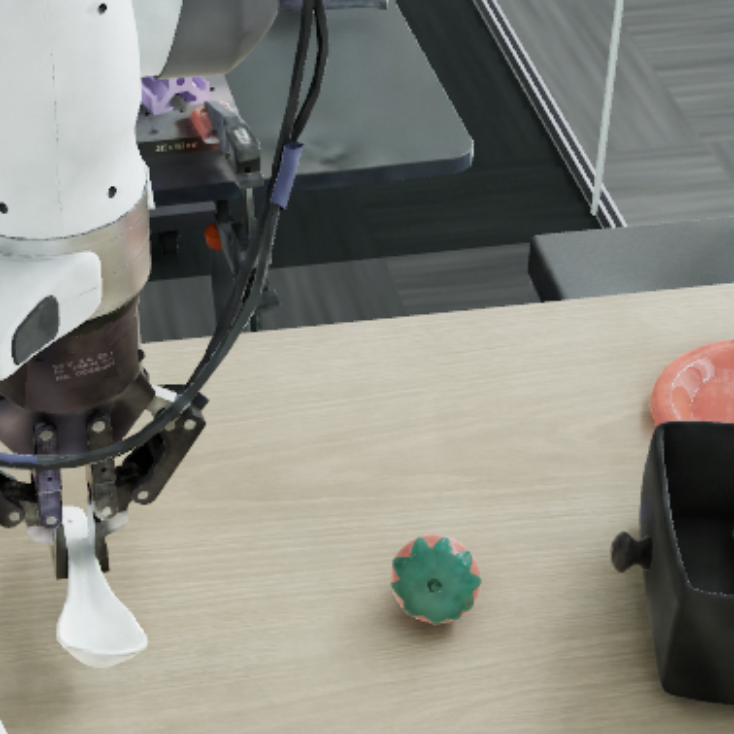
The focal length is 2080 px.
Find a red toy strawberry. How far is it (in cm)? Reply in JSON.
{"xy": [449, 589], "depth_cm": 104.1}
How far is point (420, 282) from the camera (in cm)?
262.9
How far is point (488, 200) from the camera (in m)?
2.78
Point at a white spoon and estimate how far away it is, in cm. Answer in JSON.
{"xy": [103, 637], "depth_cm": 102.5}
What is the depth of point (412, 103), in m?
1.49
